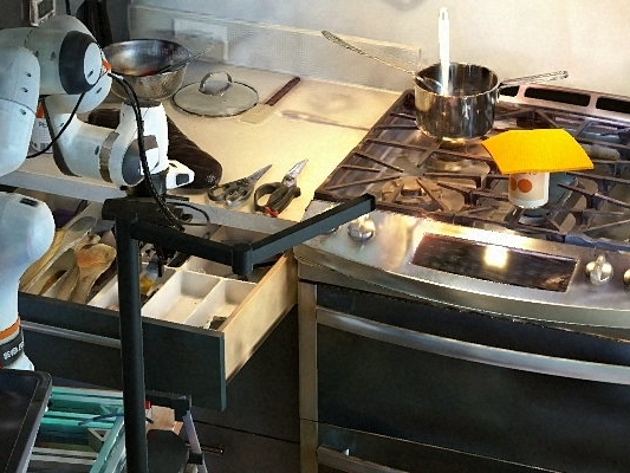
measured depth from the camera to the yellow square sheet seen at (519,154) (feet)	14.2
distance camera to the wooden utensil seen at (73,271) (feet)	14.7
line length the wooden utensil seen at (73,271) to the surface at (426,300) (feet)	2.2
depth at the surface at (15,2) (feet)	15.3
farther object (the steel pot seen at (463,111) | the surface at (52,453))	steel pot seen at (463,111)
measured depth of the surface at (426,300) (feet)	14.3
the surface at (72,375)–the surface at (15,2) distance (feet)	2.6
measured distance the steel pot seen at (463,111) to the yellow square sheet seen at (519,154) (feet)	1.0
